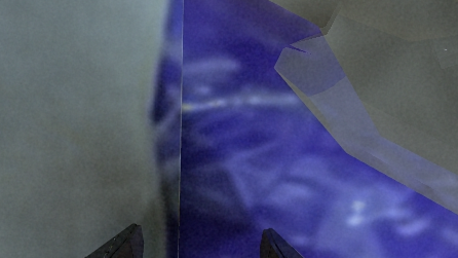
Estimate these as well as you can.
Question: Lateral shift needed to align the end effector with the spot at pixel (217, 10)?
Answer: 0.4 cm right

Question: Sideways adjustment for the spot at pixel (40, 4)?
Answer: 4.9 cm left

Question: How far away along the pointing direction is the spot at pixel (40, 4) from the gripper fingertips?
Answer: 4.8 cm

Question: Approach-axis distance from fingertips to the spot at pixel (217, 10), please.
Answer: 4.8 cm

